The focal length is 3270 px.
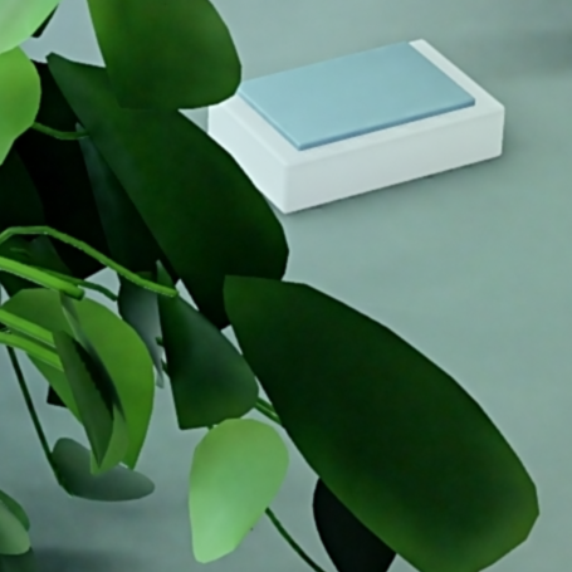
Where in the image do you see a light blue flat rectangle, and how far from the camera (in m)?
(301, 117), 1.333 m

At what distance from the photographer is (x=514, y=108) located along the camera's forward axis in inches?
55.19

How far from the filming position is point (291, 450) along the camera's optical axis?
118.7cm

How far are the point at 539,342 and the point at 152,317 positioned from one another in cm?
28.0

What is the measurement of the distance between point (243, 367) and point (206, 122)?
0.446 m

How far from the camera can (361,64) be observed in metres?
1.372

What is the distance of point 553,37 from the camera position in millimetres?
1457

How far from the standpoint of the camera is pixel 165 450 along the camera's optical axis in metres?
1.184

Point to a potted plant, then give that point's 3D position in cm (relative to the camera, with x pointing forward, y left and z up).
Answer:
(444, 470), at (94.8, -4.6, -5.4)

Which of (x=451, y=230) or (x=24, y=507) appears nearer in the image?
(x=24, y=507)

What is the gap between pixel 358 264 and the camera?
50.93 inches

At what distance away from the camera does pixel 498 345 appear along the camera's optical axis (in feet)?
4.098

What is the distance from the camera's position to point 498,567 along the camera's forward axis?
3.718ft

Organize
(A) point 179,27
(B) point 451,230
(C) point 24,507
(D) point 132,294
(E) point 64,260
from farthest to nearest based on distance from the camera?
1. (B) point 451,230
2. (C) point 24,507
3. (E) point 64,260
4. (D) point 132,294
5. (A) point 179,27

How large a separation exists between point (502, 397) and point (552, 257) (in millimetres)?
102

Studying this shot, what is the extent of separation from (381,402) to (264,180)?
0.409 m

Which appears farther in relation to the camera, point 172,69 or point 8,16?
point 172,69

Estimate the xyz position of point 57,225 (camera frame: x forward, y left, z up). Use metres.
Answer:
(1.059, 0.074, 0.020)

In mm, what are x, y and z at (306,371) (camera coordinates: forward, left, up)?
(918, -6, -24)
